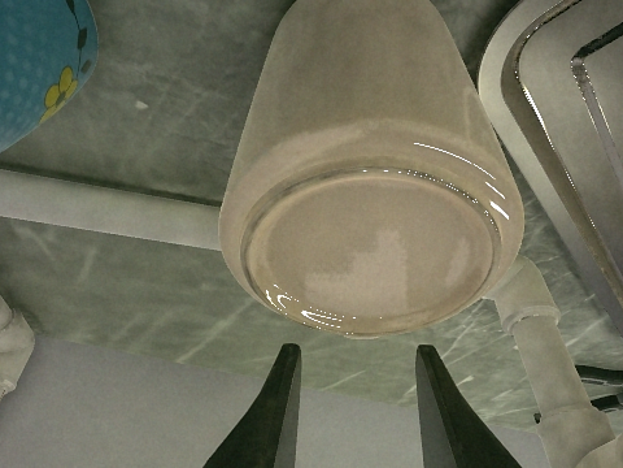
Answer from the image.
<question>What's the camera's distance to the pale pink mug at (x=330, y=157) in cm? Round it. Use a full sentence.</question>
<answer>The pale pink mug at (x=330, y=157) lies at roughly 9cm from the camera.</answer>
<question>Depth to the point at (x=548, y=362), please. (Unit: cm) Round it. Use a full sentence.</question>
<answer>The photo places the point at (x=548, y=362) at a depth of 21cm.</answer>
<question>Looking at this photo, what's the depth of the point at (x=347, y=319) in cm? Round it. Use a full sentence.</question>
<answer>The estimated depth of the point at (x=347, y=319) from the camera is 14cm.</answer>
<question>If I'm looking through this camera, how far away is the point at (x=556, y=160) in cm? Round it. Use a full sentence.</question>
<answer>The photo places the point at (x=556, y=160) at a depth of 22cm.</answer>
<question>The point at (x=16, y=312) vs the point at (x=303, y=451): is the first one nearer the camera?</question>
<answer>Yep</answer>
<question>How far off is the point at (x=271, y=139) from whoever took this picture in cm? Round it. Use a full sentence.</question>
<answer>Looking through the camera, the point at (x=271, y=139) is about 10cm away.</answer>
